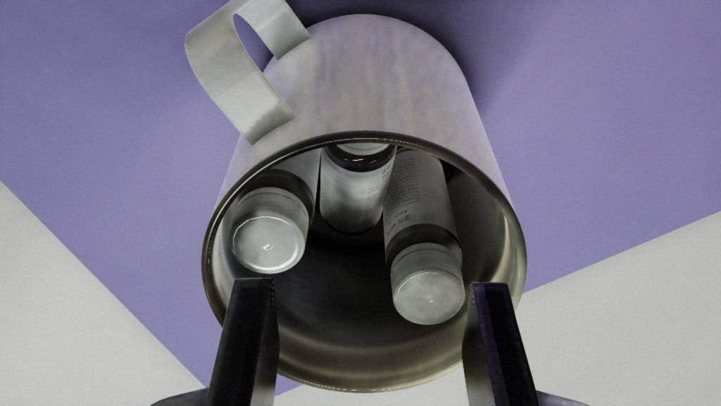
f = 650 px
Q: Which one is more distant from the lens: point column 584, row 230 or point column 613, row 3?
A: Point column 584, row 230.
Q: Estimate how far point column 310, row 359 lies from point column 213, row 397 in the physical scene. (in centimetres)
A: Roughly 9.4cm.
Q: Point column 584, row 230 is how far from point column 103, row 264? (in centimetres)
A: Roughly 21.2cm.
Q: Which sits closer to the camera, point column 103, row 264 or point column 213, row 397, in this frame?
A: Point column 213, row 397.
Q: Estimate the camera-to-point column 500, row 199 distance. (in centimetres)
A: Roughly 15.7cm.
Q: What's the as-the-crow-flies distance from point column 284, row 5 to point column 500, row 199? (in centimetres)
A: Roughly 10.2cm.
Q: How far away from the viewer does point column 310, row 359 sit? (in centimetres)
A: Roughly 19.6cm.
